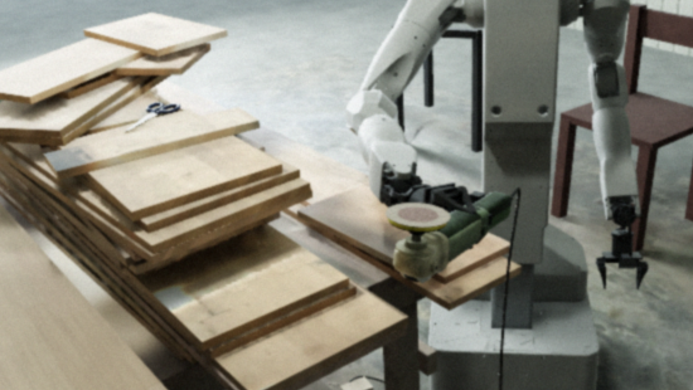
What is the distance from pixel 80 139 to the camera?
5.737 feet

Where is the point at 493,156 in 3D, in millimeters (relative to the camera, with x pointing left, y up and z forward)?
(-404, 106, 2315)

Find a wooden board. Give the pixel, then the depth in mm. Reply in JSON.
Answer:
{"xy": [121, 181], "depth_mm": 1542}

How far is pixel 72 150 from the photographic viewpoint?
5.399ft

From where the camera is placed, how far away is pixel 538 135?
2249mm

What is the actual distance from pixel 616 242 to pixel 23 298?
5.183ft

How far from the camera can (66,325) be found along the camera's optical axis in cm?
147.3

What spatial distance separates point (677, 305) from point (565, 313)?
0.670 metres

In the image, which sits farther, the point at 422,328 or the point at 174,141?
the point at 422,328

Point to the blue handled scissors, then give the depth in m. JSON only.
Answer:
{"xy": [145, 118], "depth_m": 1.816}

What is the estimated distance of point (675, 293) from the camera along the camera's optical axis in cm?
311.2

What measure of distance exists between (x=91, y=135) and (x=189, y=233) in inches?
18.26

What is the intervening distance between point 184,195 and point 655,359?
192.1cm

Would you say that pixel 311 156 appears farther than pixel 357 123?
Yes

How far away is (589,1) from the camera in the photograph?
2.119 metres

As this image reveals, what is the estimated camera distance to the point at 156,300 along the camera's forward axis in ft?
4.847

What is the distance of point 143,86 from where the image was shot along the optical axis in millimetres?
1987

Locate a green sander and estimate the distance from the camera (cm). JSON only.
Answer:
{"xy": [415, 258], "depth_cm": 130.3}

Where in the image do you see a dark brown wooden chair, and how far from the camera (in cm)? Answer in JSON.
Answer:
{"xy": [652, 144], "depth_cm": 319.5}

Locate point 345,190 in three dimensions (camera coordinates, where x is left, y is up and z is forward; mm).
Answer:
(1, 11, 2026)

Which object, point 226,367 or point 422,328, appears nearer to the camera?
point 226,367
